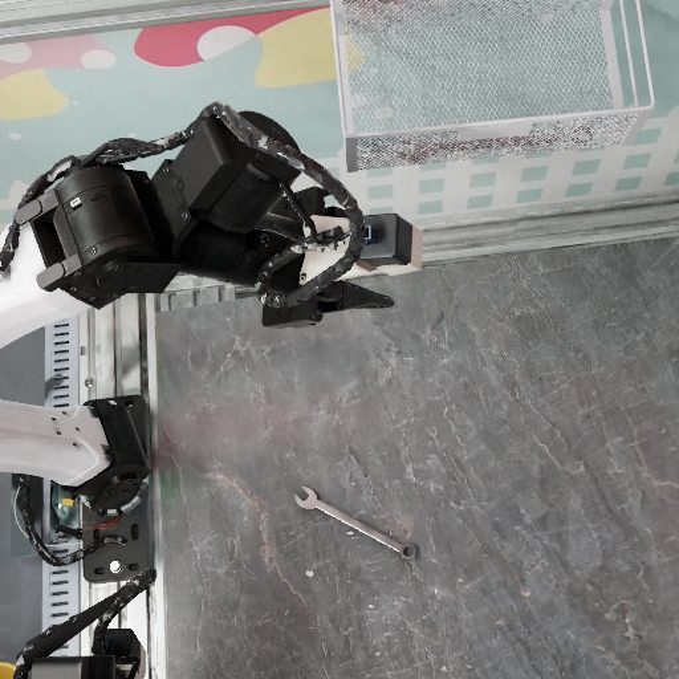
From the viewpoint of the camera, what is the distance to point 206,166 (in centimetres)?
67.9

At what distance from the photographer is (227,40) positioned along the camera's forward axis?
3.185 feet

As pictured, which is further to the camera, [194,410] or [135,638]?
[194,410]

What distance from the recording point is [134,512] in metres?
1.118

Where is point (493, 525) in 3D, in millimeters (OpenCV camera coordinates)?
(162, 195, 1110)

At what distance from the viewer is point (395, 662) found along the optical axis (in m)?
1.063

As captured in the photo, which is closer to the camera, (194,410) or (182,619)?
(182,619)

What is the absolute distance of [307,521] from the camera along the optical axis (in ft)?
3.687

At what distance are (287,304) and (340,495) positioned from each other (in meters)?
0.452

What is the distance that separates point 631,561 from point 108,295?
64.2cm

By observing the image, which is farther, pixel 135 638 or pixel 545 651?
pixel 545 651

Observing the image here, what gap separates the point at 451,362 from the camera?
1.185 meters

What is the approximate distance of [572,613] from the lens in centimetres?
107.1

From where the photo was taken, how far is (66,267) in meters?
0.679

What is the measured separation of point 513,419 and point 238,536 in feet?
1.059

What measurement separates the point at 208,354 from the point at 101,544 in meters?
0.242

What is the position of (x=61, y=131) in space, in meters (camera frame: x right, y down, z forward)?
(-0.280, -0.209, 1.069)
